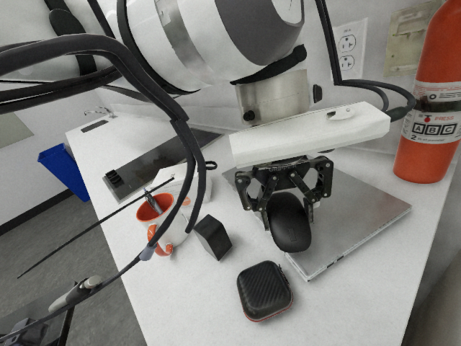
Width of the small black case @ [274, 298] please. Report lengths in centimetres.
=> 7.5 centimetres
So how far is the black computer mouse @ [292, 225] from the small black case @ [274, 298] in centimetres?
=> 10.3 centimetres
